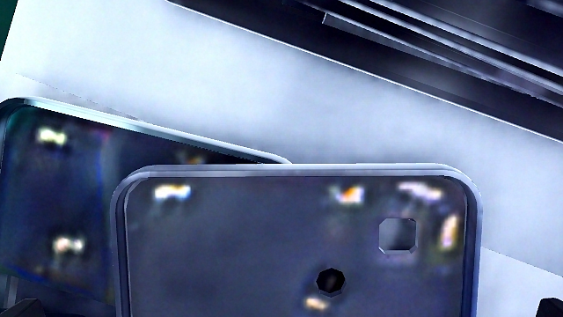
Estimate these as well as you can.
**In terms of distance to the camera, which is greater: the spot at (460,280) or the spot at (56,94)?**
the spot at (56,94)

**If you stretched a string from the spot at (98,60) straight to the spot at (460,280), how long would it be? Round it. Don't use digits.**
eleven centimetres

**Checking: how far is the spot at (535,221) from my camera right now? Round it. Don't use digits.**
thirteen centimetres

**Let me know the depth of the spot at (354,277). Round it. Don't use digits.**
twelve centimetres

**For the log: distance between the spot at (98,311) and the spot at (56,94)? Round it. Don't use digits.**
six centimetres

